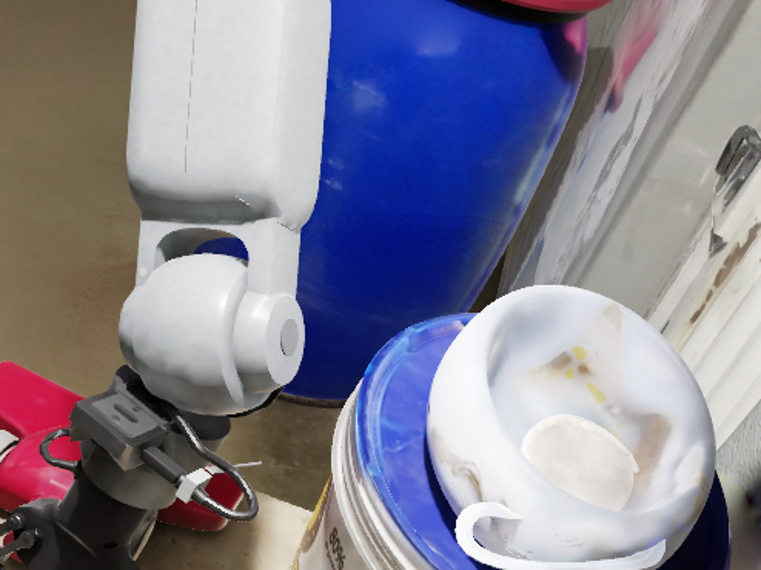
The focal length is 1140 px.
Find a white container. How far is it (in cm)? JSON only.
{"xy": [481, 458], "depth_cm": 65.2}
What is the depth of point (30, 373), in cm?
94.6
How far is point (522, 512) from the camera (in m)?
0.643
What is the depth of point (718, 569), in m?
0.758
